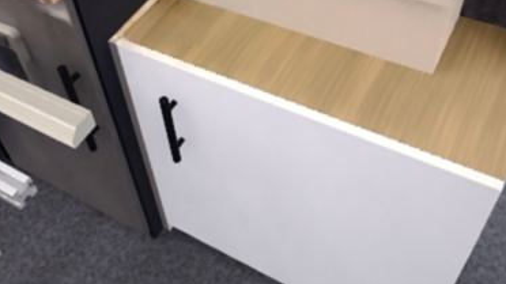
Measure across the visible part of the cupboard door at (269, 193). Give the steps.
True size ~ 45.5 cm
Endpoints: (145, 147), (463, 266)
Size in pixels = sqrt((463 - 145)**2 + (266 - 147)**2) = 340 px
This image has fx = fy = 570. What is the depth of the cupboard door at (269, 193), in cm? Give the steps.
Depth = focal length * true size / size in pixels = 570 * 45.5 / 340 = 76.3 cm
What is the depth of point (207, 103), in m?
0.702
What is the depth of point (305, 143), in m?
0.648
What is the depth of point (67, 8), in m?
0.652
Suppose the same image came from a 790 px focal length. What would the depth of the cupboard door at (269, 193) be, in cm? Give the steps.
Depth = focal length * true size / size in pixels = 790 * 45.5 / 340 = 105.7 cm
